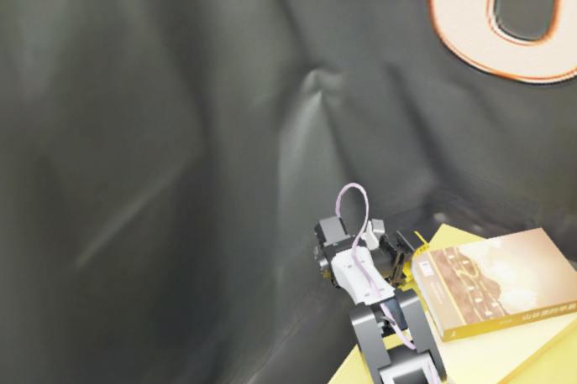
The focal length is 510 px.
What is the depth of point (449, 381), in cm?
86.0
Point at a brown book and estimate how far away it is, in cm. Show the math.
Location: (539, 282)
Edges: (423, 300), (571, 265)
Apparent size = √((571 - 423)² + (300 - 265)²) = 152 px
True size ≈ 27.3 cm
Distance from the camera = focal length · true size / apparent size = 510 · 27.3 / 152 = 91.6 cm
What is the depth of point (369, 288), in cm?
67.5
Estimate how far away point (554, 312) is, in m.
0.866
